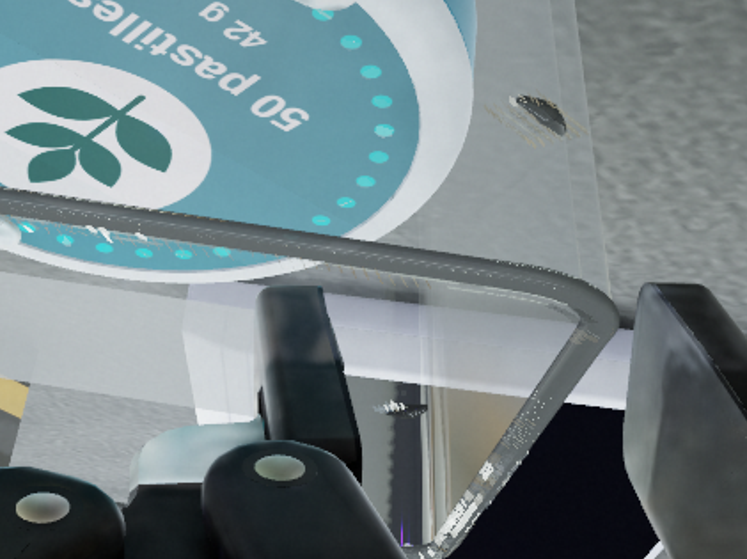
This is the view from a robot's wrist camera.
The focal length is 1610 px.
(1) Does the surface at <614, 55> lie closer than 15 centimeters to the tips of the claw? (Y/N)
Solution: Y
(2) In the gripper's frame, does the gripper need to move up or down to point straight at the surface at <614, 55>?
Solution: up
